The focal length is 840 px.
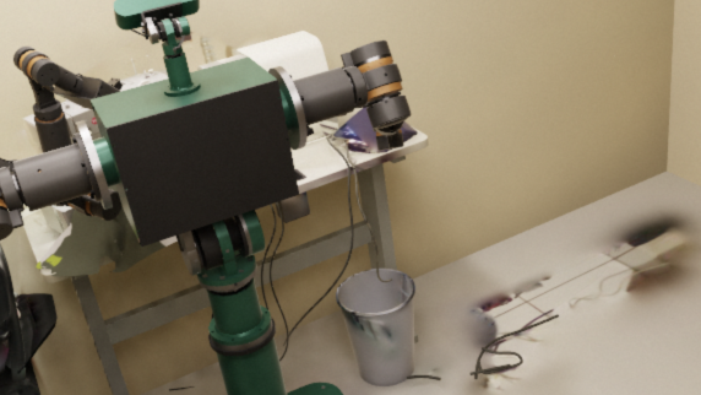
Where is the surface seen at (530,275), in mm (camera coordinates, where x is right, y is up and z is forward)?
(641, -278, 3001)

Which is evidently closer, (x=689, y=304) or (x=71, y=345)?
(x=71, y=345)

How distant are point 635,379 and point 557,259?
2.226 feet

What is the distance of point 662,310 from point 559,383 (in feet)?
1.604

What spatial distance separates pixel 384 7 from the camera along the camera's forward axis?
8.582 feet

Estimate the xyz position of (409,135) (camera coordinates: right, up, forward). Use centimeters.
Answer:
(16.6, 17.2, 234.5)

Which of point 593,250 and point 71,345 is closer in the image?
point 71,345

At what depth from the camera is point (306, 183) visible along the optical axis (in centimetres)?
220.4

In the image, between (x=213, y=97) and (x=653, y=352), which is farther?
(x=653, y=352)

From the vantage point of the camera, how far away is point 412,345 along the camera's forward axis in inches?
101.48

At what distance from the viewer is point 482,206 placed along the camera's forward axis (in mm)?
3111

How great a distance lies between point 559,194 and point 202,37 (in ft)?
5.197

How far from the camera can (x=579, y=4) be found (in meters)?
2.972

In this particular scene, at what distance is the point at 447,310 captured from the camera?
288.5 cm

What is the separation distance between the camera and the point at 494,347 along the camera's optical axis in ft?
8.798

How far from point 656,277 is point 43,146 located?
2.069 meters

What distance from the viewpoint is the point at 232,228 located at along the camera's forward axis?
5.540ft

